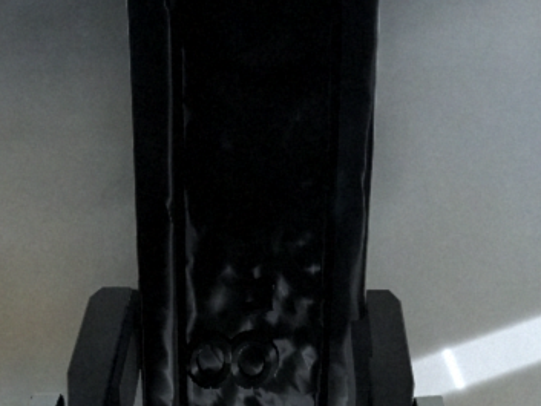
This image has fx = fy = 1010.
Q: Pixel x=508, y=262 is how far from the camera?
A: 252 mm
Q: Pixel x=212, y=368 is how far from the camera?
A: 213 mm
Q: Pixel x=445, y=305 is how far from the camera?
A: 257 mm
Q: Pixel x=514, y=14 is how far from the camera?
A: 229 mm
